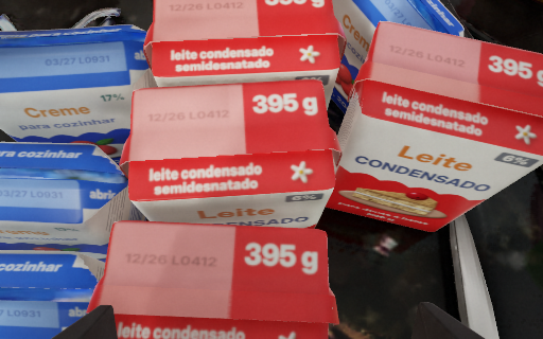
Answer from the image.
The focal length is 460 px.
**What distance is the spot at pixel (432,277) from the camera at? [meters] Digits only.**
0.249

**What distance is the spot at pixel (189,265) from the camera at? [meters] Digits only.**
0.136

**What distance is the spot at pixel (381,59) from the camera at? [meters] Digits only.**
0.161

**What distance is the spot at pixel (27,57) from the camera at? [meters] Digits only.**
0.183

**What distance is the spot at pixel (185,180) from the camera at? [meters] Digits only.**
0.146

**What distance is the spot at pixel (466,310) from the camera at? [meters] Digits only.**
0.233

